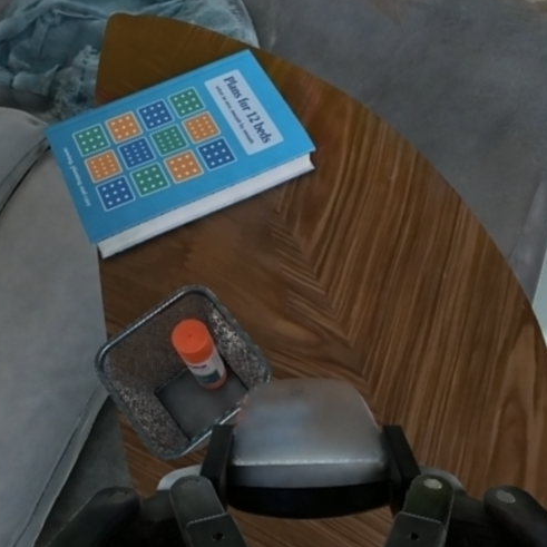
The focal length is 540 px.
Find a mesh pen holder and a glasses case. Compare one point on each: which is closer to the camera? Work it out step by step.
Mesh pen holder: at (186, 412), depth ≈ 47.3 cm
Glasses case: at (330, 470), depth ≈ 17.2 cm
Compare the depths: 17.2 < 47.3
Closer to the camera: glasses case
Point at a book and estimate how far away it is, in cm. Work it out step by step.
Pixel: (165, 162)
Edges: (71, 195), (286, 103)
Size in the image = sqrt((286 - 71)^2 + (195 - 103)^2) = 234 px
Actual size ≈ 23.4 cm
Distance = focal length * actual size / size in the image = 540 * 23.4 / 234 = 54.0 cm
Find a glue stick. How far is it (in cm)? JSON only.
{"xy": [211, 375], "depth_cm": 44.6}
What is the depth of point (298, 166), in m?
0.562
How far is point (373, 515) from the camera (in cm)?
44.0
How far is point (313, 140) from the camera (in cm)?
58.6
